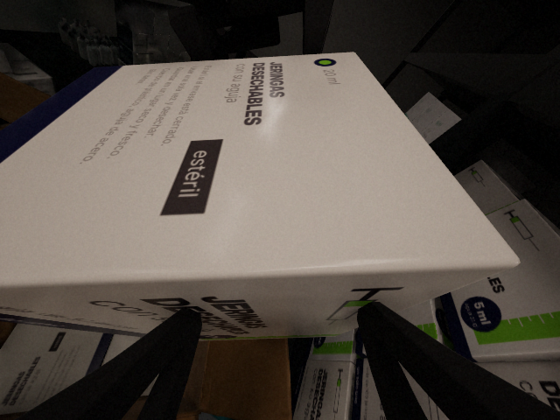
Query: distance from camera to point (519, 59)? (Unit: cm) Number only.
Result: 40.8
Query: how far away is the white syringe box at (294, 179) from the camera in this shot
(Unit: cm) Number only.
Result: 6.1
Query: For this image, determine the depth of point (317, 87). (Unit: cm) Number only.
Result: 10.0
Query: Point (230, 66) or point (157, 137), which one's closer?
Result: point (157, 137)
Query: What's the distance from my viewpoint to point (153, 39)? (Unit: cm) Number only.
Result: 136.7
Query: distance the white syringe box at (294, 179) and point (317, 87)
(Unit: cm) Number only.
Result: 6.7
Query: Can you estimate how far point (153, 39) is from point (157, 137)? (Unit: cm) Number only.
Result: 193.2
